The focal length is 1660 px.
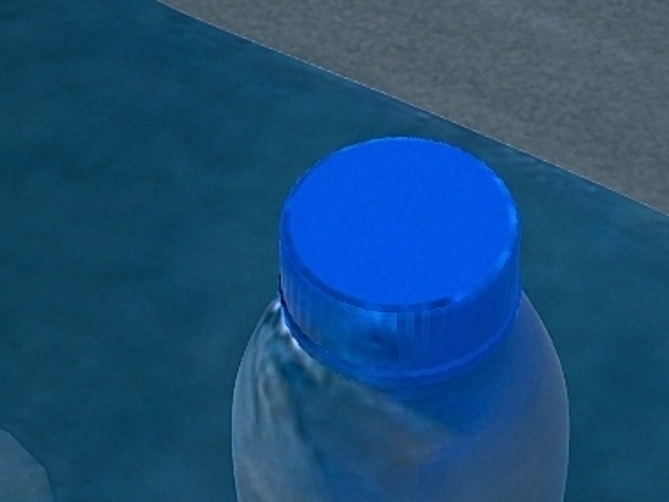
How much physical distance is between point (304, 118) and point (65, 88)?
8.7 centimetres

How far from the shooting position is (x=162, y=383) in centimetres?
50.9

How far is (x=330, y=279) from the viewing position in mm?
261

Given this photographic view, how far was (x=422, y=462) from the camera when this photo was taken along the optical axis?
0.913ft

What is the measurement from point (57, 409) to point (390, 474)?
24.4 centimetres

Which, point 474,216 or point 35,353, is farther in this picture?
point 35,353

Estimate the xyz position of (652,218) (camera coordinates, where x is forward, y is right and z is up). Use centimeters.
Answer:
(54.6, 10.6, 1.1)

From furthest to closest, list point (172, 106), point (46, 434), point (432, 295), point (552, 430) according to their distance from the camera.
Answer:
point (172, 106)
point (46, 434)
point (552, 430)
point (432, 295)

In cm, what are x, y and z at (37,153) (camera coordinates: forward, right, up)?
(57.5, -10.2, 3.4)

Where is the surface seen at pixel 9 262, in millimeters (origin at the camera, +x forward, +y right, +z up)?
(543, -105, -4)

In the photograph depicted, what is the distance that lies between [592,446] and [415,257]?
0.241m

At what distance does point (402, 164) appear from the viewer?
0.276 meters

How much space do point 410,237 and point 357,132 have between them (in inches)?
12.34

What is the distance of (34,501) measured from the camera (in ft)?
1.586

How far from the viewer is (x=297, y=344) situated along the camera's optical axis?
0.933ft

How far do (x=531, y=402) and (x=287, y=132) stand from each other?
0.303 m

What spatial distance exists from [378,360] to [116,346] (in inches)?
10.42

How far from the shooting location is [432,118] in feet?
1.903

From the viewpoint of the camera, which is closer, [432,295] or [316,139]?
[432,295]

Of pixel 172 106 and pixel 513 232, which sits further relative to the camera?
pixel 172 106

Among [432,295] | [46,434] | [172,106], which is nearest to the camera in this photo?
[432,295]

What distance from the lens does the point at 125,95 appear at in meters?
0.592

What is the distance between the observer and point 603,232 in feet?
1.780
